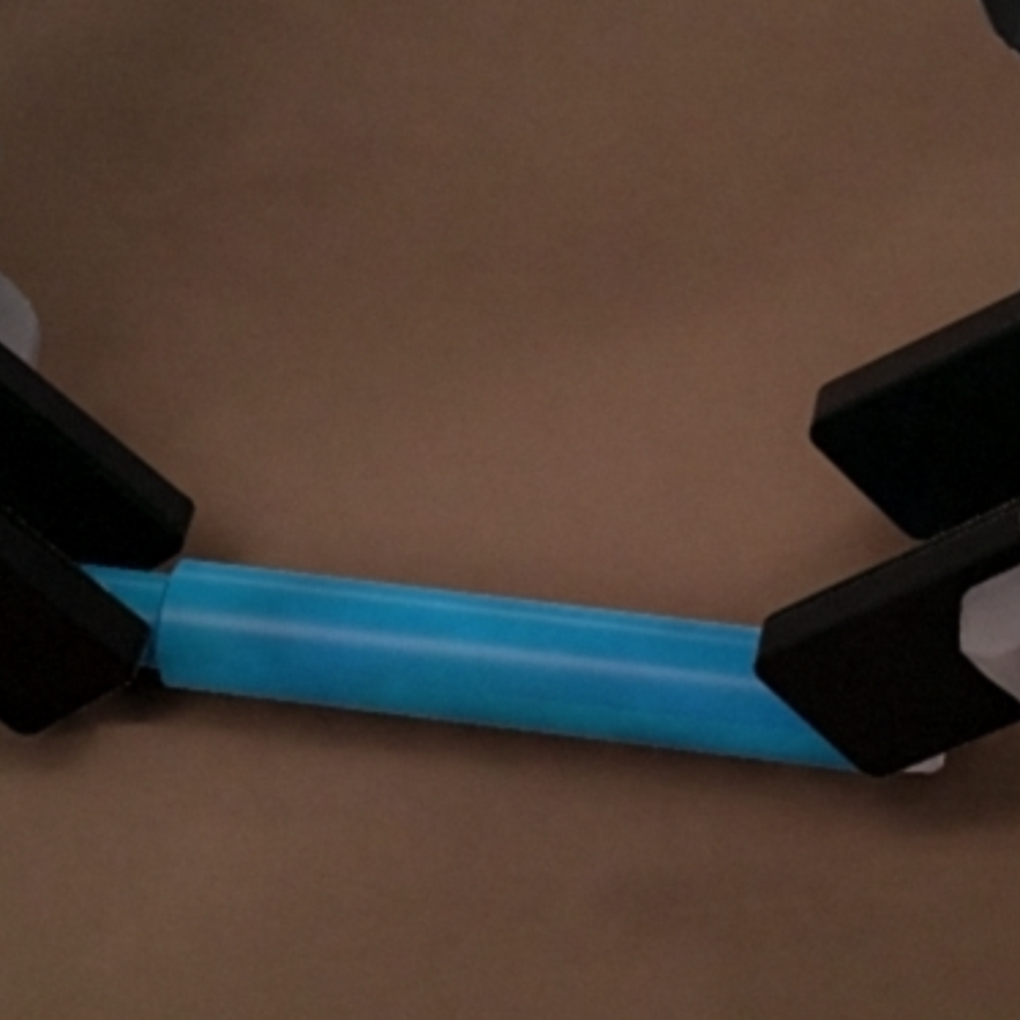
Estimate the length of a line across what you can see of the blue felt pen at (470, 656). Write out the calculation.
True size ~ 1.5 cm
Endpoints: (462, 722), (478, 594)
Apparent size = sqrt((478 - 462)**2 + (722 - 594)**2) = 129 px
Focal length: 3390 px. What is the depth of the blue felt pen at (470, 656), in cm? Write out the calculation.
Depth = focal length * true size / apparent size = 3390 * 1.5 / 129 = 39.4 cm
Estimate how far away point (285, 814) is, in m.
0.389
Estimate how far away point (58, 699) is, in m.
0.392
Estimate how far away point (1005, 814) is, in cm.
39.0
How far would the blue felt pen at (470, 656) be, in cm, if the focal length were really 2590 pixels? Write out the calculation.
Depth = focal length * true size / apparent size = 2590 * 1.5 / 129 = 30.1 cm
